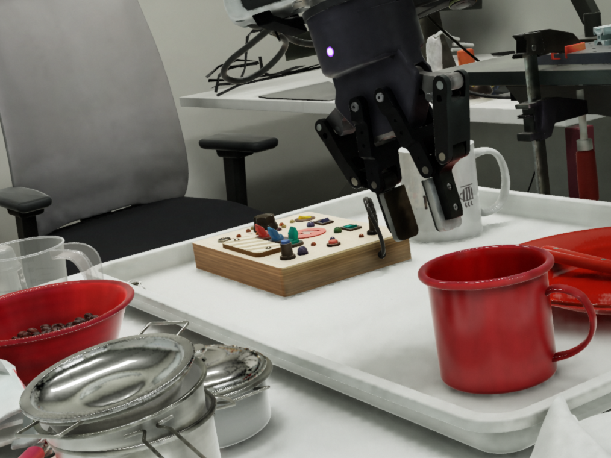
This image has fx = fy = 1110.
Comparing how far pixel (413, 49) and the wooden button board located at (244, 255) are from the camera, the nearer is pixel (413, 49).
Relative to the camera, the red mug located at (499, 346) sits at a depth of 72.3 centimetres.
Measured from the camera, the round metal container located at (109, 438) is 57.7 centimetres away.
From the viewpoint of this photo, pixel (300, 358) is 79.8 centimetres away.
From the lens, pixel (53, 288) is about 100.1 centimetres away.
